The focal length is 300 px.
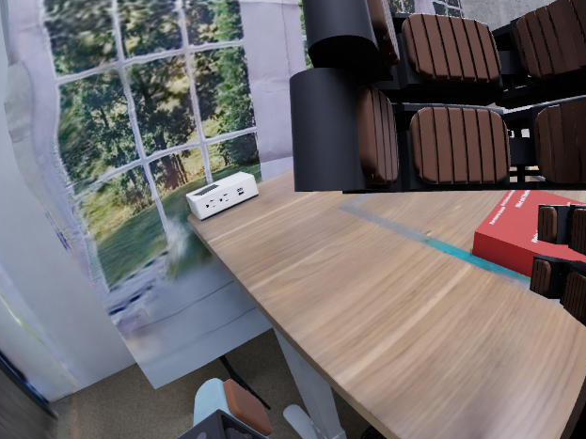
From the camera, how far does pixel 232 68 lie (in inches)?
22.37

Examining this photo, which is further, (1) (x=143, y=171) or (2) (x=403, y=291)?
(1) (x=143, y=171)

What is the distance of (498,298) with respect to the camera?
252 mm

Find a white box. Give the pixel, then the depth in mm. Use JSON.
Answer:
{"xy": [245, 184], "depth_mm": 613}

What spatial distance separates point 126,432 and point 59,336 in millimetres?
559

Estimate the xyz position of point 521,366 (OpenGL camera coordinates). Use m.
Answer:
(0.193, -0.124, -0.180)

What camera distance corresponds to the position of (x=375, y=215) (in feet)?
1.50

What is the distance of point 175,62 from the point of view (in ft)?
1.65

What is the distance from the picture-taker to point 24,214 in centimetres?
88.0

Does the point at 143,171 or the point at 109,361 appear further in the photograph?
the point at 109,361

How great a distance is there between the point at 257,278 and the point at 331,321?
0.13m

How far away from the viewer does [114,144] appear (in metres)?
0.49

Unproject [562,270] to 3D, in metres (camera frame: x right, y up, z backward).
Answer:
(0.135, -0.026, -0.106)

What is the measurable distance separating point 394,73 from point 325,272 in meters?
0.32

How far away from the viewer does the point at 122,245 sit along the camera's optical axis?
557mm

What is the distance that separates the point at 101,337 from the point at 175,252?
3.342ft

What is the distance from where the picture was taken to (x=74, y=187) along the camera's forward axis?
0.47 meters

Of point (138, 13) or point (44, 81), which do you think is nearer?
point (44, 81)
